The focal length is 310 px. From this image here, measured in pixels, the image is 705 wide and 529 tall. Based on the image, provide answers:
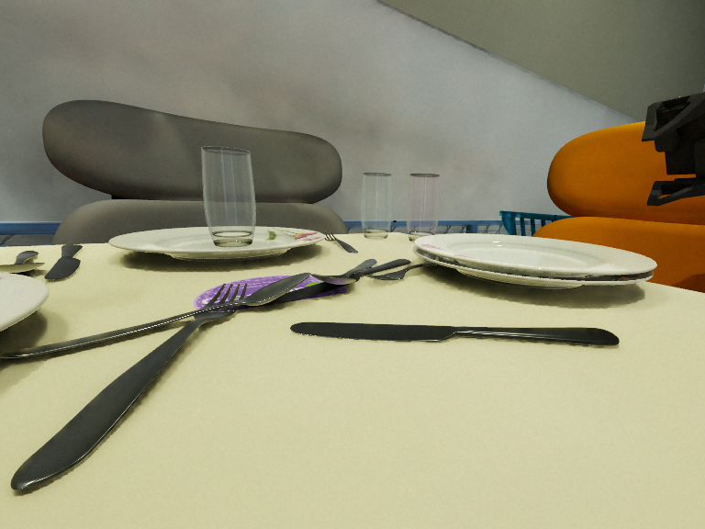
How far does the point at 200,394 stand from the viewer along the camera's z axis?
148mm

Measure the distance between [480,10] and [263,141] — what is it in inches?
49.13

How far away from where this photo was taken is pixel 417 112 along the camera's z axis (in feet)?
4.27

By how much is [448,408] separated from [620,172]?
837 mm

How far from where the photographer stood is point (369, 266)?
385mm

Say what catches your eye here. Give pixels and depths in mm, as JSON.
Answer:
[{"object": "steel knife", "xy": [364, 332], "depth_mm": 201}, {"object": "fork", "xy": [85, 421], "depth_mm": 130}]

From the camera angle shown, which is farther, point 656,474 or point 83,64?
point 83,64

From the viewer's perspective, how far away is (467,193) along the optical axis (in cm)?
153.0

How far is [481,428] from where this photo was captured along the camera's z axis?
4.53 inches

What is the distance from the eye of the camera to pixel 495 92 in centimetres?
148.0

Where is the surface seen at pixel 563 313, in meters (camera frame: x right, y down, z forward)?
(0.178, 0.041, 0.229)

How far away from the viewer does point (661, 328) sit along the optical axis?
196 mm

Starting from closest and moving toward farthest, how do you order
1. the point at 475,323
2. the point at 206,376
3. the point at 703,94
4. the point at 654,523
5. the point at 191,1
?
the point at 654,523 < the point at 206,376 < the point at 475,323 < the point at 703,94 < the point at 191,1

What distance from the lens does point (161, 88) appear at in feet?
3.07

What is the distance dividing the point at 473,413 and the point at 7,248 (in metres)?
0.65

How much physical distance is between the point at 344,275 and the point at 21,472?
0.780 feet

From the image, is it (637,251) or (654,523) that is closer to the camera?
(654,523)

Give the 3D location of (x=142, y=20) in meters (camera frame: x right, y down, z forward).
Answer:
(-0.526, -0.635, 0.894)
